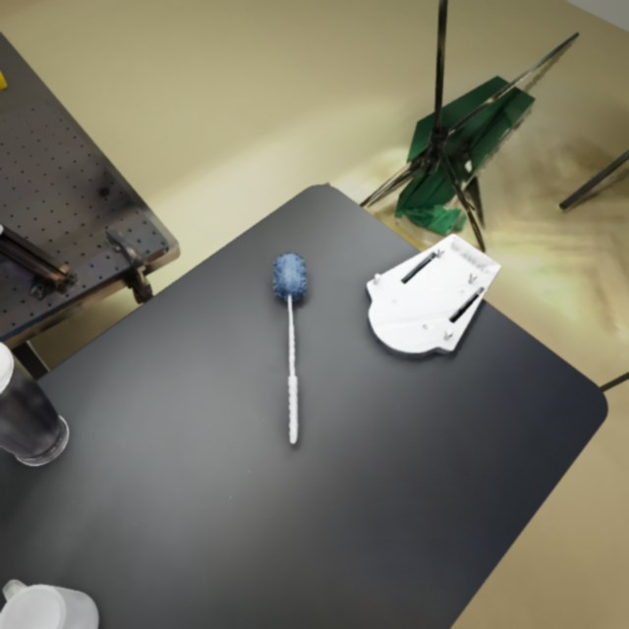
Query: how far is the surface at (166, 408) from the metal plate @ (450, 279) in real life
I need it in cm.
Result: The metal plate @ (450, 279) and the surface at (166, 408) are 54.1 centimetres apart.
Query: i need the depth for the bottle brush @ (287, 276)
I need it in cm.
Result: The z-distance from the camera to the bottle brush @ (287, 276) is 98.6 centimetres.
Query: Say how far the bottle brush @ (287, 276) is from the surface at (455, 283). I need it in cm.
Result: Straight-line distance, the bottle brush @ (287, 276) to the surface at (455, 283): 30.5 centimetres.
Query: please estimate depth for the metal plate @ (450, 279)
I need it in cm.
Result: The metal plate @ (450, 279) appears at a camera distance of 103.7 centimetres.
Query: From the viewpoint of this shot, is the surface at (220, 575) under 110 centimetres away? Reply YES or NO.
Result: YES
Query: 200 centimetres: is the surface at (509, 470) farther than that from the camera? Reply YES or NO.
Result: NO
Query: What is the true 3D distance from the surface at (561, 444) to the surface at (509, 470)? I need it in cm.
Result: The direct distance between the surface at (561, 444) and the surface at (509, 470) works out to 10.1 centimetres.
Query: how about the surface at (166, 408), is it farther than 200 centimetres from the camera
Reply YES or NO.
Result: NO
